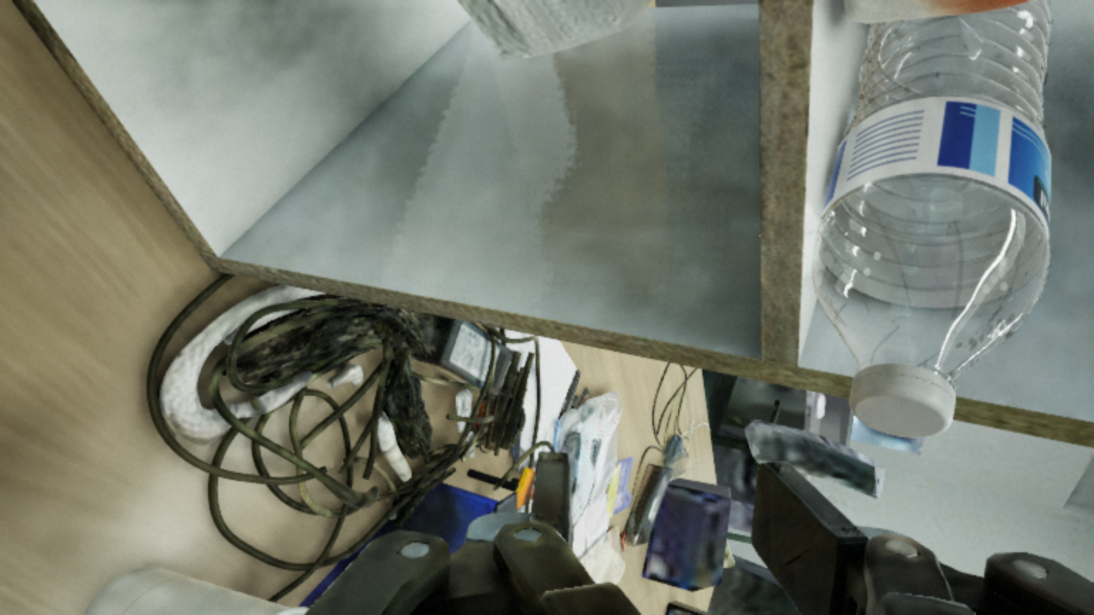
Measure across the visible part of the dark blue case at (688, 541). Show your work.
Actual size: about 20.5 cm
Edges: (680, 587), (699, 481)
Size in pixels = sqrt((699 - 680)^2 + (587 - 481)^2) = 108 px
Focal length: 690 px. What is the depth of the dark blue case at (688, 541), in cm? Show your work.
Depth = focal length * actual size / size in pixels = 690 * 20.5 / 108 = 131.0 cm
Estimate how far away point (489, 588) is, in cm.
11.1
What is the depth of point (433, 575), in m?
0.11
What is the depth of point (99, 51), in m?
0.30
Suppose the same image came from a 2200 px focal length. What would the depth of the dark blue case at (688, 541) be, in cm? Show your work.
Depth = focal length * actual size / size in pixels = 2200 * 20.5 / 108 = 417.6 cm
